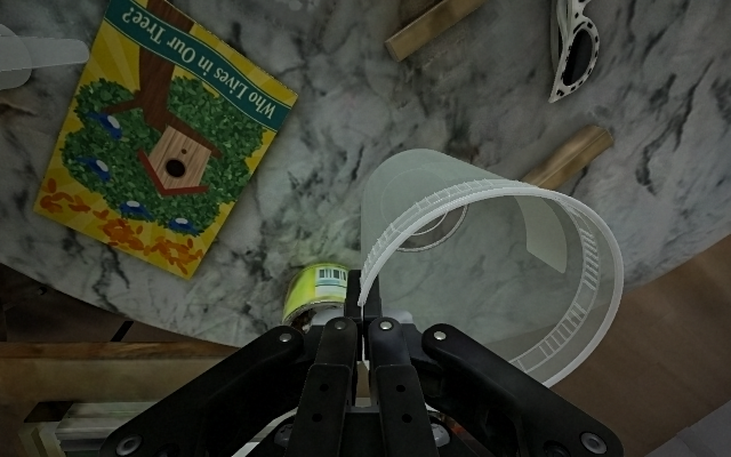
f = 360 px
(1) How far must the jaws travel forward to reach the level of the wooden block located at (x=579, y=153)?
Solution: 0.155 m
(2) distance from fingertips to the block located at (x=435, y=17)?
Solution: 0.193 m
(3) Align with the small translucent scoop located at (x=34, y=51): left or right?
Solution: left
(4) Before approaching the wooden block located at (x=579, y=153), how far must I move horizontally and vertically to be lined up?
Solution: 0.181 m to the right and 0.029 m up
